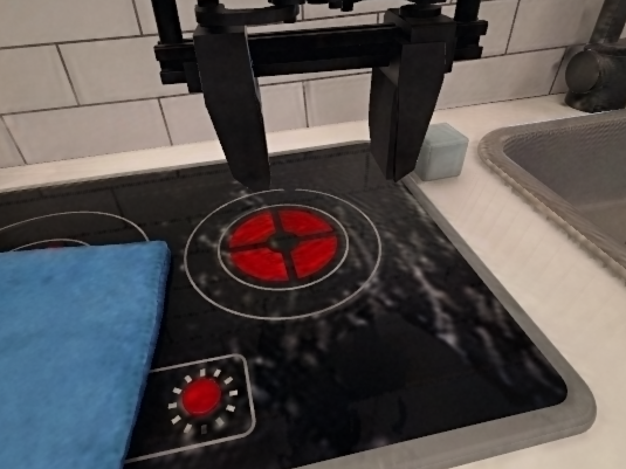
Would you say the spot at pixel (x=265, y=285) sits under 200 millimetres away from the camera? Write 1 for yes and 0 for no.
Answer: 1
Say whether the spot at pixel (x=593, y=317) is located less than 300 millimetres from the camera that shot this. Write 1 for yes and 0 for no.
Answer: 1
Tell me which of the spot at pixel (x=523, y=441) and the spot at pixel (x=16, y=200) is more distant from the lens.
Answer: The spot at pixel (x=16, y=200).
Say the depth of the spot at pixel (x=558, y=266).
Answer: Roughly 180 millimetres.
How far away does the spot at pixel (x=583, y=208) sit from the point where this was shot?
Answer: Roughly 316 millimetres.
